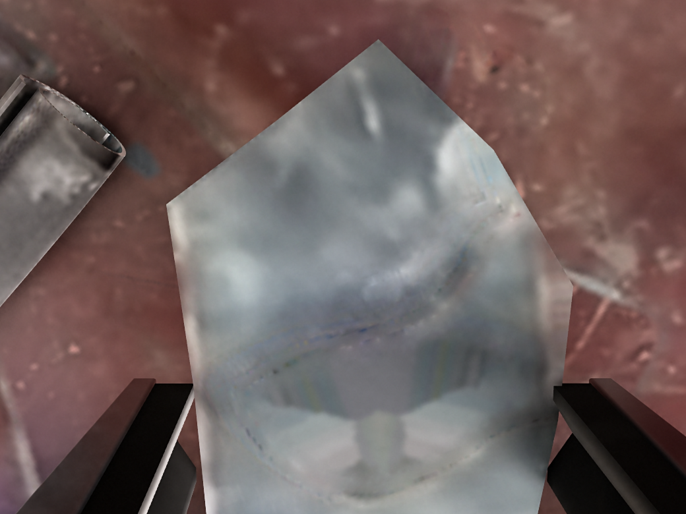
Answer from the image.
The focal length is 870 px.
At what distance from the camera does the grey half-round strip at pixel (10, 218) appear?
Estimated at 18.1 centimetres.
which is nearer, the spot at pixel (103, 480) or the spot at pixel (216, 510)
the spot at pixel (103, 480)
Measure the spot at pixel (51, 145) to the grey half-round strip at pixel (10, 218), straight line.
Best guess: 1.8 centimetres.
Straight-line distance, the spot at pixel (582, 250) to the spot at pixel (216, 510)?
Looks like 10.5 centimetres.
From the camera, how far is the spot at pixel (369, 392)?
Estimated at 16.7 centimetres.
